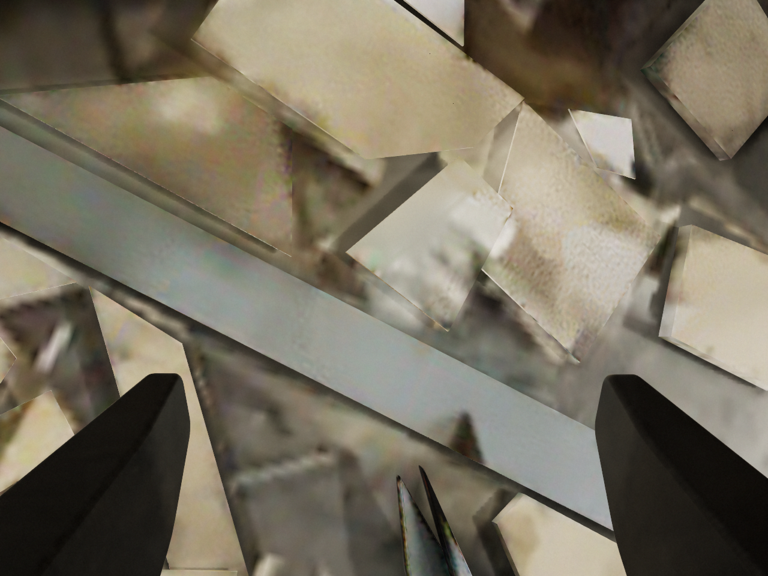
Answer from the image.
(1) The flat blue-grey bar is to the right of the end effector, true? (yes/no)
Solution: No.
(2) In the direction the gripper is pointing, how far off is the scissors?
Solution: 3.8 centimeters from the fingertips.
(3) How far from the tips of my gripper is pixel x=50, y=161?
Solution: Around 9.8 centimeters, I'd say.
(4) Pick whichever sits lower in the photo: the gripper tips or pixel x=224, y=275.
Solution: In the photo, the gripper tips appear lower than pixel x=224, y=275.
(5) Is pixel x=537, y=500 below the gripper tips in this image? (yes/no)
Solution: Yes.
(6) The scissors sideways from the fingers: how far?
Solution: Maybe 1.4 centimeters right.
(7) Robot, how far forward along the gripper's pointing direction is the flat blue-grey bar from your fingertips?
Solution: About 6.4 centimeters.
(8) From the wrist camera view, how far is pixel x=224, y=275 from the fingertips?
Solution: 7.7 centimeters.
